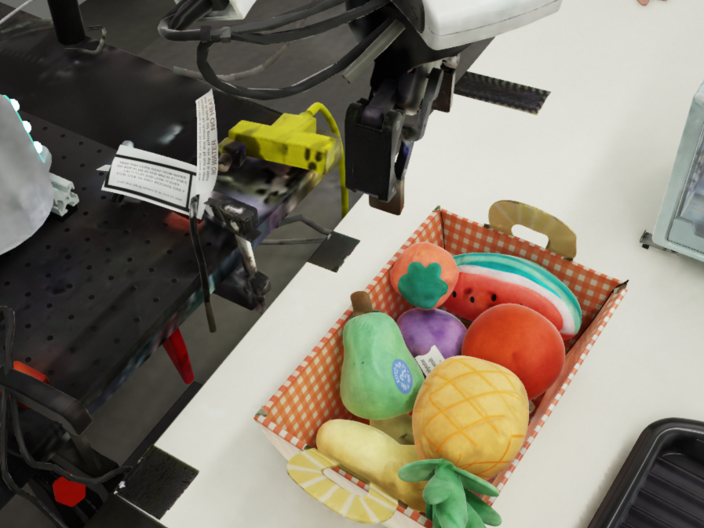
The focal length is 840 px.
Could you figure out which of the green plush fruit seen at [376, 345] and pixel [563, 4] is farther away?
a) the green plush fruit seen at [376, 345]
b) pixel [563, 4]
b
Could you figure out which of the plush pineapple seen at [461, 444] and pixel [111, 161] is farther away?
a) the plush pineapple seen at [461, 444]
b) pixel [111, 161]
b
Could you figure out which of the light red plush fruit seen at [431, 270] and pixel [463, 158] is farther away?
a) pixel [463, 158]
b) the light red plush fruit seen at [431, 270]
a
